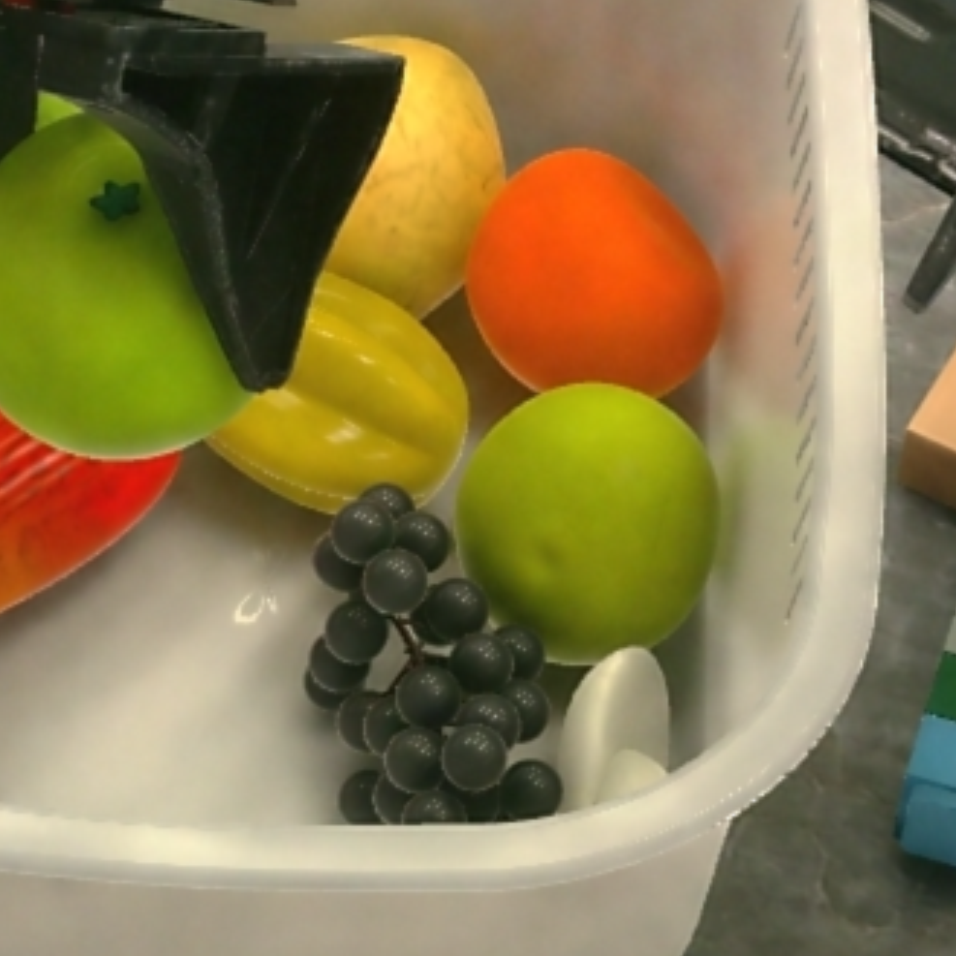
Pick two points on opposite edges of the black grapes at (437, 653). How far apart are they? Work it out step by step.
True size ≈ 6.1 cm
Edge pixels: (305, 671), (542, 640)
Apparent size = √((542 − 305)² + (671 − 640)²) = 239 px
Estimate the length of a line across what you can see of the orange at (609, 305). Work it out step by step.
True size ≈ 7.1 cm
Edge pixels: (497, 193), (684, 380)
Apparent size = √((684 − 497)² + (380 − 193)²) = 264 px
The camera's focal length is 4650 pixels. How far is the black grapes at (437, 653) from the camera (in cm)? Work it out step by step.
Depth = focal length × true size ÷ apparent size = 4650 × 6.1 ÷ 239 = 118.7 cm
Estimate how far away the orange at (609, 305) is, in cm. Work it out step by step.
Depth = focal length × true size ÷ apparent size = 4650 × 7.1 ÷ 264 = 125.1 cm
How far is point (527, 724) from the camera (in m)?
1.166
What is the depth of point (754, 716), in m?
1.046
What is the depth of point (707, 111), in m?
1.265
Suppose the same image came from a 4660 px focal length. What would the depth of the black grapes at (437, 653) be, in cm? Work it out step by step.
Depth = focal length × true size ÷ apparent size = 4660 × 6.1 ÷ 239 = 118.9 cm
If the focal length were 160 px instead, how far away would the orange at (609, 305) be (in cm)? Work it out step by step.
Depth = focal length × true size ÷ apparent size = 160 × 7.1 ÷ 264 = 4.3 cm
